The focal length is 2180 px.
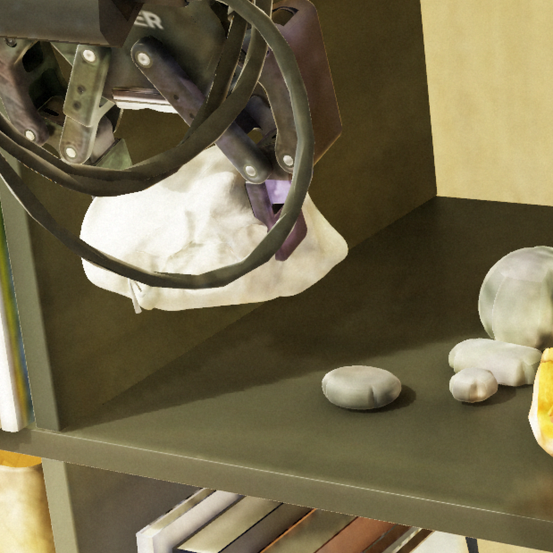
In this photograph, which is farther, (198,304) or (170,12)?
(198,304)

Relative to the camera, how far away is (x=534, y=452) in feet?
3.309

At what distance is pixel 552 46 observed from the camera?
132.4 centimetres

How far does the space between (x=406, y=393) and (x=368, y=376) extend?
22 mm

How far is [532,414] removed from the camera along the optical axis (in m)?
0.989

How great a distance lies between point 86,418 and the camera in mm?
1107

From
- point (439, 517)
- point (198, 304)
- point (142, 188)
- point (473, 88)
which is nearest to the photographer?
point (142, 188)

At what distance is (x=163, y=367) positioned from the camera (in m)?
1.161

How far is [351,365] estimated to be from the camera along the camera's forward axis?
1134mm

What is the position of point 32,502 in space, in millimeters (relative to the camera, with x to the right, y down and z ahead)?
(-126, 117, 1128)

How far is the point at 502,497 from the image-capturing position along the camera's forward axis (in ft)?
3.176

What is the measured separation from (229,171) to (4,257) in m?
0.278

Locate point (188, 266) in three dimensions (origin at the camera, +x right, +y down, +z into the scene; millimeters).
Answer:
(-33, -4, 817)

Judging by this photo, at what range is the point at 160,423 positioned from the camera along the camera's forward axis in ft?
3.574

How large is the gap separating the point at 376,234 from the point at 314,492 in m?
0.346

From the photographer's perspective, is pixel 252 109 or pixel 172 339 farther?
pixel 172 339

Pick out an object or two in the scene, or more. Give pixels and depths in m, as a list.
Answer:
- flat grey pebble (366,389): 1.069 m
- small pebble (481,387): 1.063 m

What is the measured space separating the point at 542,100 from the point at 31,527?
43.1 centimetres
